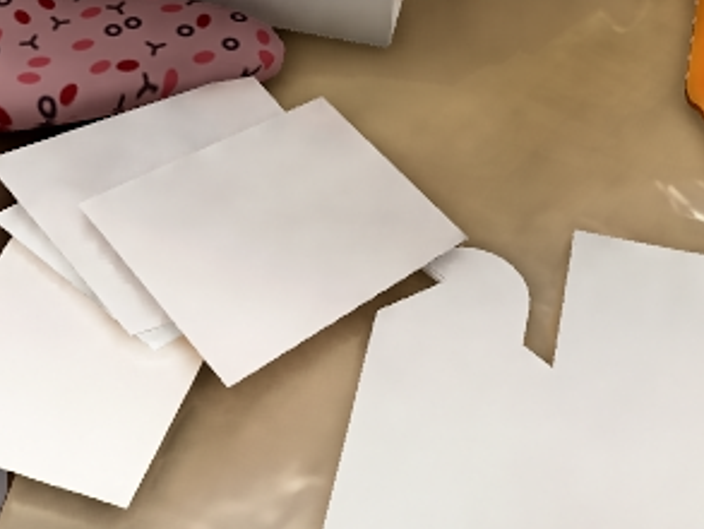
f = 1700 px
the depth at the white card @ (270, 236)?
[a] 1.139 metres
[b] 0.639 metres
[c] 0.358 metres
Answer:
b
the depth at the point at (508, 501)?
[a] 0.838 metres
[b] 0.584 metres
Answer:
b
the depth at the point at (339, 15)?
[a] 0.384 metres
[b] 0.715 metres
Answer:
b
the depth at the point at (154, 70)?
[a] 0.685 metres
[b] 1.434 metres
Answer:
a
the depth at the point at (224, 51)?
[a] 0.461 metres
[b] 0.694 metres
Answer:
b
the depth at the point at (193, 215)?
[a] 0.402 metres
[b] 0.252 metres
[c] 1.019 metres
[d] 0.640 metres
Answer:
d
